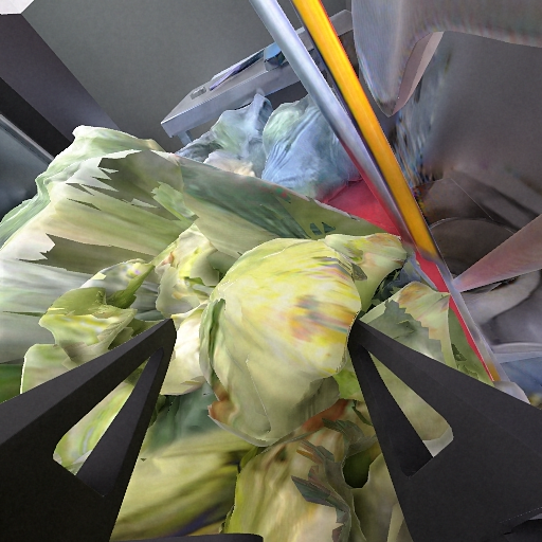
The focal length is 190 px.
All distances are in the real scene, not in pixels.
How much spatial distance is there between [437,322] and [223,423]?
0.549ft

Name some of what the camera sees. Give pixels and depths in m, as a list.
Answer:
- light grey pole (342,125): 0.305 m

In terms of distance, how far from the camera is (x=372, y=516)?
115 mm

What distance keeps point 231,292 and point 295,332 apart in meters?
0.040

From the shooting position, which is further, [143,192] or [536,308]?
[536,308]

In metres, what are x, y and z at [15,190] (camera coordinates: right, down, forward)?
(-1.240, -0.393, 0.911)

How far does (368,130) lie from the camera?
277 mm

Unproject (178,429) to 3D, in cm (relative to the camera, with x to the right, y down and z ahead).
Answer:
(-6.8, 11.7, 13.9)

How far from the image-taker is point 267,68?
19.92 inches

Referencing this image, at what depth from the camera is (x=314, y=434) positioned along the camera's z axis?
137 millimetres

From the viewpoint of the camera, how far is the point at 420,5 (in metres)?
0.141

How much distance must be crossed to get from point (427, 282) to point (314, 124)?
1.392 ft

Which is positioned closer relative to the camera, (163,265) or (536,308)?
(163,265)

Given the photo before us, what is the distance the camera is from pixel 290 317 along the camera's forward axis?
3.01 inches

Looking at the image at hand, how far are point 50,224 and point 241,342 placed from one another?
0.832 feet

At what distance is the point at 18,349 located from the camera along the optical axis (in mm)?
184

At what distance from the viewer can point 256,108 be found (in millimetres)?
563

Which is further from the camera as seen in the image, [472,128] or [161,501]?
[472,128]
